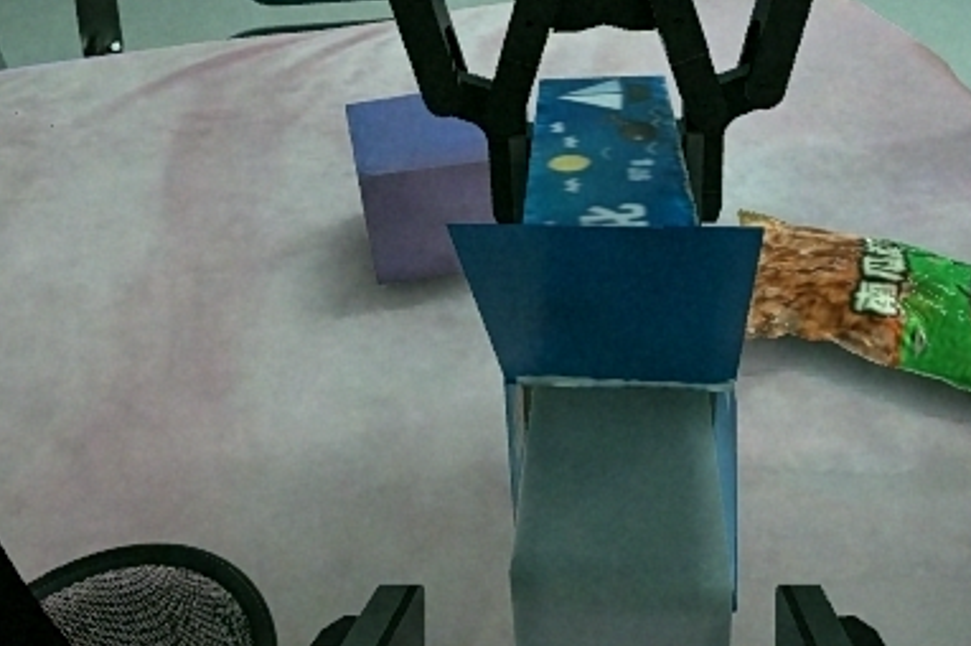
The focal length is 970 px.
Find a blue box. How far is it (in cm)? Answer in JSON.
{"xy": [626, 253], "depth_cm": 14.4}
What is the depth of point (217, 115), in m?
0.64
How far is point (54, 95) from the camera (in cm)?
65.9
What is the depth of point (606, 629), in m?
0.15
